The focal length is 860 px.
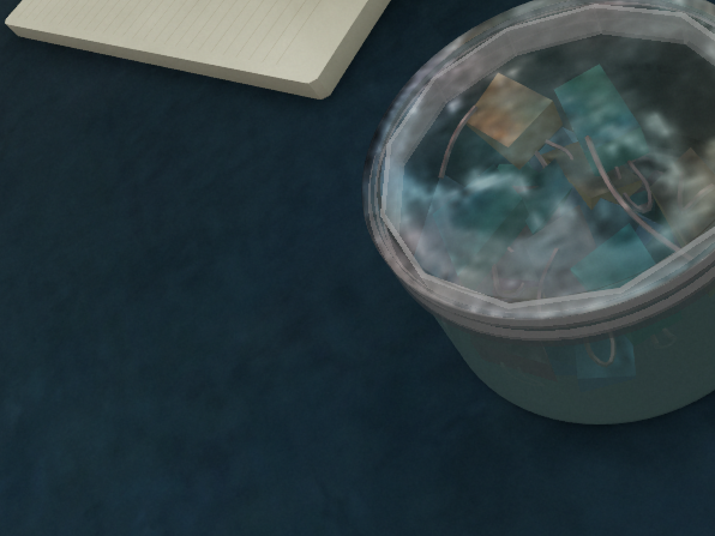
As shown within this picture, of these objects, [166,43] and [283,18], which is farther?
[166,43]

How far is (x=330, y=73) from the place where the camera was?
36.0 centimetres

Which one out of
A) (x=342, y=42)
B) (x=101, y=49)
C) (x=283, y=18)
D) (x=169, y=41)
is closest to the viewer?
(x=342, y=42)

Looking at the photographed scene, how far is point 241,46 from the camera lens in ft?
1.281

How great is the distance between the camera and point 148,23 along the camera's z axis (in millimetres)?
437

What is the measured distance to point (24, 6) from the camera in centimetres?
50.8

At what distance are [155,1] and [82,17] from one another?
52mm

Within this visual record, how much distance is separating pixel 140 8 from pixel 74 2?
2.36 inches

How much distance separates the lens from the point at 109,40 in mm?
444

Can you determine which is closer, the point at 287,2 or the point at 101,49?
the point at 287,2

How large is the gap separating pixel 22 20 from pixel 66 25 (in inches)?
1.77

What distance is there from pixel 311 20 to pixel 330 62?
0.103ft

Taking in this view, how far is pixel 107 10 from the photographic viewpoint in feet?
1.518

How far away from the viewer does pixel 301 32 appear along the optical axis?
37.7cm

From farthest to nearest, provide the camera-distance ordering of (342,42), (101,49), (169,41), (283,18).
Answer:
(101,49) → (169,41) → (283,18) → (342,42)

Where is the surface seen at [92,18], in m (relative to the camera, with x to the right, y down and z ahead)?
(-0.143, -0.135, 0.464)

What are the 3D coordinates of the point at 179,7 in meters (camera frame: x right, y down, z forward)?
(-0.090, -0.131, 0.432)

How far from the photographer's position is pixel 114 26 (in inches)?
17.69

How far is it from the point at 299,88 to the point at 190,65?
0.238ft

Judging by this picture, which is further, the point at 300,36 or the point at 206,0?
the point at 206,0

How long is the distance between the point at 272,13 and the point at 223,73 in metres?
0.035

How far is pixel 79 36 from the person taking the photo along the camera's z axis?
1.508 ft

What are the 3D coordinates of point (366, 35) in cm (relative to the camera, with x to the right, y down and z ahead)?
(0.4, -10.0, 37.2)
